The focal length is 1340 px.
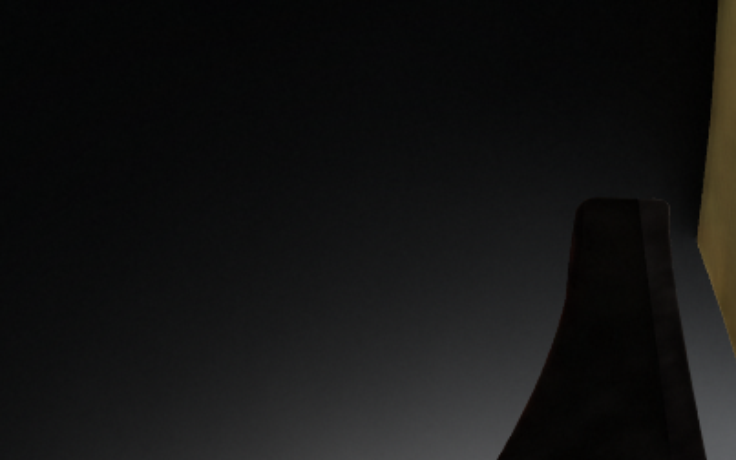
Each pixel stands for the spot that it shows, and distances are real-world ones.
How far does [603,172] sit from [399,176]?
0.024 meters

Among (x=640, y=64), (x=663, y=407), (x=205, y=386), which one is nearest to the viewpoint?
(x=663, y=407)

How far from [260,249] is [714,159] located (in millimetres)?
56

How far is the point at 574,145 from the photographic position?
0.156 m

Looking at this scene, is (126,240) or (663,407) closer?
(663,407)

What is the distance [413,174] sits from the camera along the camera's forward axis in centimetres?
16.0

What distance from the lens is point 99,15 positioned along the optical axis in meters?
0.155

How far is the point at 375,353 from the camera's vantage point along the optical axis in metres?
0.170

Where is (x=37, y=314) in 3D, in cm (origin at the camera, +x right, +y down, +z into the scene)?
(-4.1, 1.1, 17.2)

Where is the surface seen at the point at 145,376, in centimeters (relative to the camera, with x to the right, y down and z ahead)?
(-2.8, 1.9, 17.4)

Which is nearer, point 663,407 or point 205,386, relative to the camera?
point 663,407

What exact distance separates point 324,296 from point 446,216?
0.062 ft

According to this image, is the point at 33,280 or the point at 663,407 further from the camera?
the point at 33,280

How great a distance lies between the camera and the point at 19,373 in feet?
0.575

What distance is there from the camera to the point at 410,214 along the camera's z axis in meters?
0.162

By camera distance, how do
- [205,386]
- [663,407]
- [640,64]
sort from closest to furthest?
[663,407] → [640,64] → [205,386]

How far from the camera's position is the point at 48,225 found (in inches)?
6.55

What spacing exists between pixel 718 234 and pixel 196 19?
6.3 cm

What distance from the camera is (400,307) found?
0.548 feet

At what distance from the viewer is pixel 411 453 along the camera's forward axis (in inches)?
6.92

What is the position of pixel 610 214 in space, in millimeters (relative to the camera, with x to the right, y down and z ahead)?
(20, -1, 110)
